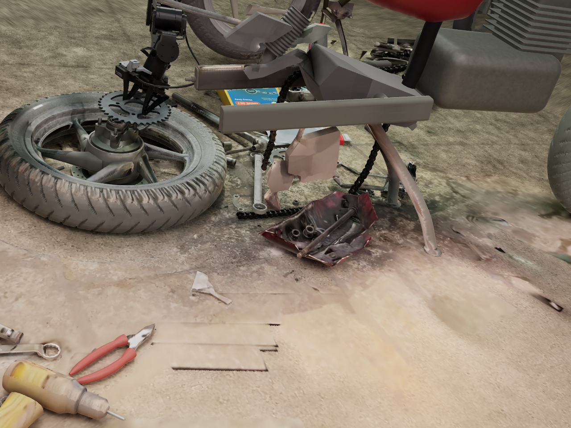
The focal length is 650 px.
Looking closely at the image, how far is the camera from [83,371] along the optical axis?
1245mm

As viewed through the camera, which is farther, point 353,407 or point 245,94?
point 245,94

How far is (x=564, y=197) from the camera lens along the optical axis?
210.7 centimetres

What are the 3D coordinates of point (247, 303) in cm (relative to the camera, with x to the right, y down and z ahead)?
(-8.8, 20.8, 150.9)

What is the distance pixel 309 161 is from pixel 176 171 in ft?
1.743

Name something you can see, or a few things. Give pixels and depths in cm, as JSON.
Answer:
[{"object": "black sprocket", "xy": [163, 106], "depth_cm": 179.0}, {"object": "silver ring spanner", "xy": [255, 157], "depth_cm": 203.6}, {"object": "red pliers", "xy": [138, 337], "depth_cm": 132.5}]

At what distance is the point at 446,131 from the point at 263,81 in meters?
1.240

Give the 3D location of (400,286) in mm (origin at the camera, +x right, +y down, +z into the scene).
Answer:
(298, 189, 1691)

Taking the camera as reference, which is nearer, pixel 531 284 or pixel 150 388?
pixel 150 388

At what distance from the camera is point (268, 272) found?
1.623 metres

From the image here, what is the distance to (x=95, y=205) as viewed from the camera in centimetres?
153.9

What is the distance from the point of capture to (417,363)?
1463 millimetres

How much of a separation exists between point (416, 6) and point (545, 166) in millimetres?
1396

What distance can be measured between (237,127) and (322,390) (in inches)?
23.16

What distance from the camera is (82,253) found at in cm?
153.4

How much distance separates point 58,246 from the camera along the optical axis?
153.5 cm

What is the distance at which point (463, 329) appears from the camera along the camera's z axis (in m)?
1.600

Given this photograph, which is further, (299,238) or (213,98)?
(213,98)
